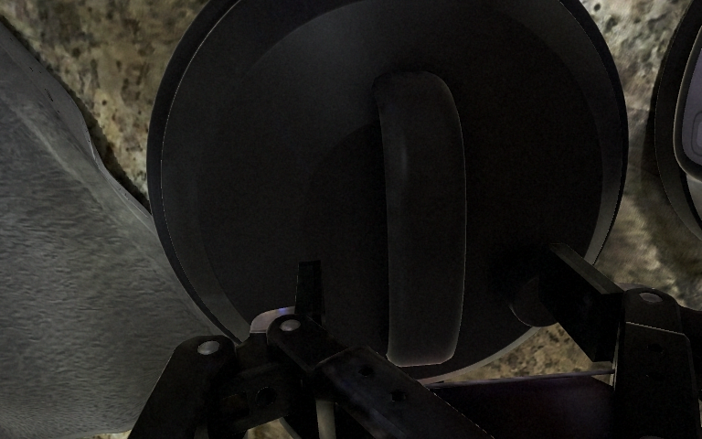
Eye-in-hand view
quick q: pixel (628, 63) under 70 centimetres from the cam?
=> Yep
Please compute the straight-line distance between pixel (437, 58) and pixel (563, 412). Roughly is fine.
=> 16 centimetres
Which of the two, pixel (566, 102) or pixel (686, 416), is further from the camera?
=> Pixel (566, 102)
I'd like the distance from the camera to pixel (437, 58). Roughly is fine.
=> 20 centimetres
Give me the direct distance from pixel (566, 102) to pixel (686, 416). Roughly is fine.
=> 17 centimetres
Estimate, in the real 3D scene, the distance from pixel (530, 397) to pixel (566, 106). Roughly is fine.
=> 17 centimetres
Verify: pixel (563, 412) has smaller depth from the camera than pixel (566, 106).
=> Yep
